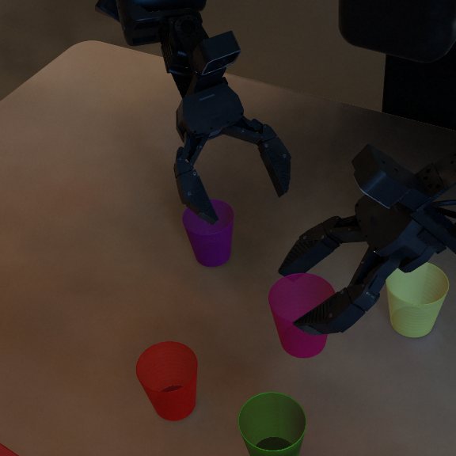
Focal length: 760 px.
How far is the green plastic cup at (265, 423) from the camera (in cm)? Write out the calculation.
Real size: about 7.7 cm
Opposite edges: (238, 423), (306, 423)
Size in the image = 306 - 238 = 68 px
Distance from the camera = focal length * real size / size in the image = 760 * 7.7 / 68 = 86.1 cm
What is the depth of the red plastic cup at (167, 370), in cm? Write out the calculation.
Real size: about 9.9 cm
Opposite edges: (167, 341), (167, 419)
Size in the image = 419 - 341 = 78 px
Distance from the camera = focal length * real size / size in the image = 760 * 9.9 / 78 = 96.5 cm
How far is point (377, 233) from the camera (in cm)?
78.4
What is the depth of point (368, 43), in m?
1.170
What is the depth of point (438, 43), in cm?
110.8
